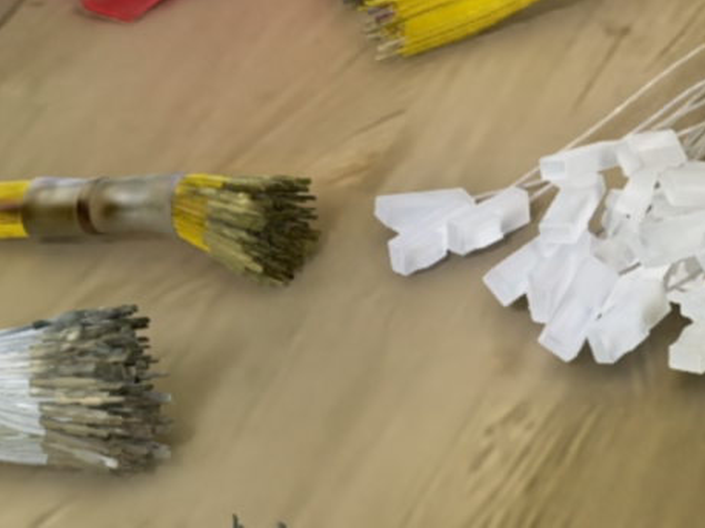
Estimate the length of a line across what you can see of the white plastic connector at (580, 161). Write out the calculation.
Actual size ≈ 1.0 cm
Opposite edges: (577, 148), (587, 185)
Size in pixels = sqrt((587 - 577)^2 + (185 - 148)^2) = 38 px
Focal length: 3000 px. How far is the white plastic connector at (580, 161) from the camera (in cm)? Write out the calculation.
Distance from the camera = focal length * actual size / size in pixels = 3000 * 1.0 / 38 = 78.9 cm
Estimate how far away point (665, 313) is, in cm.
74.3
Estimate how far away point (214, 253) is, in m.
0.803
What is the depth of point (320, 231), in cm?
81.2
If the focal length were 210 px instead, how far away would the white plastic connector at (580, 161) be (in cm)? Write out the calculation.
Distance from the camera = focal length * actual size / size in pixels = 210 * 1.0 / 38 = 5.5 cm
